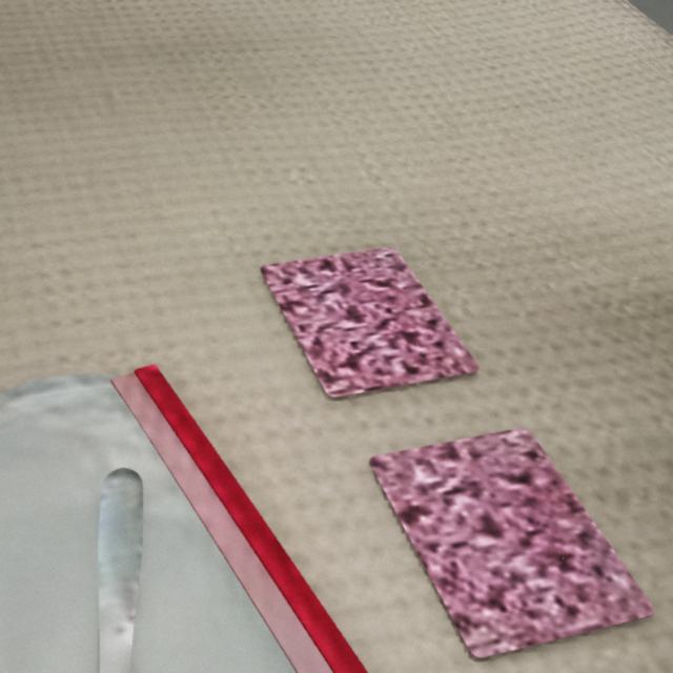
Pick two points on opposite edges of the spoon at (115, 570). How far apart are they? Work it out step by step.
Real size: about 1.2 cm
Edges: (98, 570), (140, 570)
Apparent size = 140 - 98 = 42 px
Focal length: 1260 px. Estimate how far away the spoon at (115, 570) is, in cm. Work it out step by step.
Depth = focal length * real size / apparent size = 1260 * 1.2 / 42 = 36.0 cm
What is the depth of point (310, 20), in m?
0.712
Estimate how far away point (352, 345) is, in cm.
46.1
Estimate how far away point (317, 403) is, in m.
0.436
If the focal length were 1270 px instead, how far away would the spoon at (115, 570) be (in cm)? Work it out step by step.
Depth = focal length * real size / apparent size = 1270 * 1.2 / 42 = 36.3 cm
